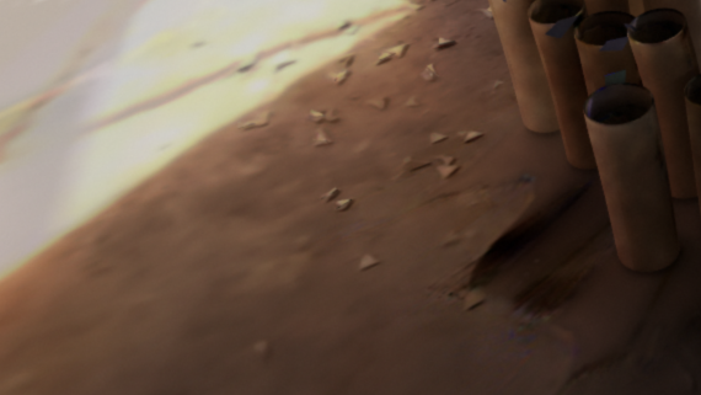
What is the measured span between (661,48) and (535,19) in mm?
331

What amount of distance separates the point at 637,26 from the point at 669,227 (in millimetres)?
405

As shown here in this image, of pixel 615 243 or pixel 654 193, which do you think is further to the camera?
pixel 615 243

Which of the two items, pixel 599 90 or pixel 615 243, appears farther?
pixel 615 243

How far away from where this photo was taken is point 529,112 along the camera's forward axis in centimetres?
310.1

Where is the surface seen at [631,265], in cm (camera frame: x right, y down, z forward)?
(57.7, 13.9, 273.5)

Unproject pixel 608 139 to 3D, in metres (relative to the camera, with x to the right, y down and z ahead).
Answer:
(0.484, -0.108, 2.503)

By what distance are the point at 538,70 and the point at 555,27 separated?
0.285 m

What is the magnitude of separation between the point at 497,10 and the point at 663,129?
46.3 centimetres

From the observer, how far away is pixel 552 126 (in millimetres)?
3110

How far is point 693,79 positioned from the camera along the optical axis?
2.585m

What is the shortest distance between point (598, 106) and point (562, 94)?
0.288 metres

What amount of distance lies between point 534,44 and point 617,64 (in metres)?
0.304

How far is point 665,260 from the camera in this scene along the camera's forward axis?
2711 millimetres

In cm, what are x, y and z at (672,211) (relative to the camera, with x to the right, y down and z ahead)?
(64.2, 2.7, 265.4)

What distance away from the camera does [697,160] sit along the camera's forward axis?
2.635m

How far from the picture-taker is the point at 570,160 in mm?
3017

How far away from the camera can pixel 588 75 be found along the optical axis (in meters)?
2.744

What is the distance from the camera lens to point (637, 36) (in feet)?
8.607

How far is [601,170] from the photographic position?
258.7 cm
